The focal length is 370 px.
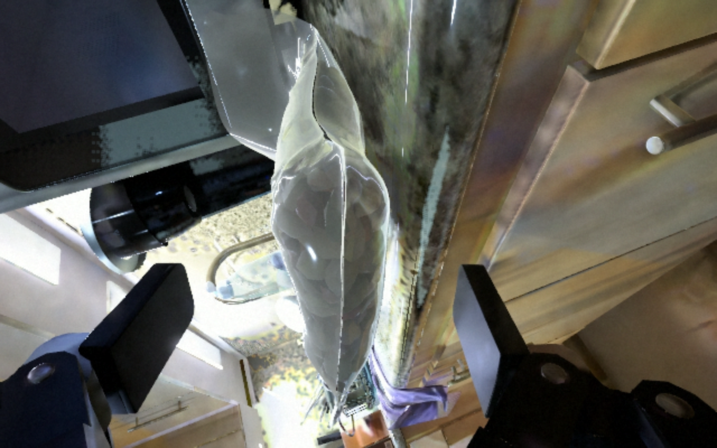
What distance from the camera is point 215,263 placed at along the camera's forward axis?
103.9 centimetres

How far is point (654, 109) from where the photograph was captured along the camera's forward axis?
237 mm

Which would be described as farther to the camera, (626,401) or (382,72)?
(382,72)

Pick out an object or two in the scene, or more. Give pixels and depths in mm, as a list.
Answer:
- dish rack (374, 389): 1128 mm
- cabinet door (578, 289): 679 mm

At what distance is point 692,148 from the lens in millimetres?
327

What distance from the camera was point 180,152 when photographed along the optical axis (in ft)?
1.06

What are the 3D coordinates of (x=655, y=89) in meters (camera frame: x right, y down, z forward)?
(0.183, -0.083, 0.228)

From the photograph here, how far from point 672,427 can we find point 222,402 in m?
1.69

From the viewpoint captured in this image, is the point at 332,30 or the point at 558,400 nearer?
the point at 558,400

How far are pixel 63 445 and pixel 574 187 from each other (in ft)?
1.11

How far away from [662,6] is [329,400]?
1.36 metres

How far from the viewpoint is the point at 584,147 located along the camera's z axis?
25.4 cm

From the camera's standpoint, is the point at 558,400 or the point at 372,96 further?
the point at 372,96

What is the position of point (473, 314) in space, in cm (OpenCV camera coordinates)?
(3.0, 2.4, 9.7)

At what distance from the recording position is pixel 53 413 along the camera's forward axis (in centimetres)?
6.4

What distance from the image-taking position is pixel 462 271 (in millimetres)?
108

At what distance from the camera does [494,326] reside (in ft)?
0.28

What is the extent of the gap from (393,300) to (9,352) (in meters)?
0.79
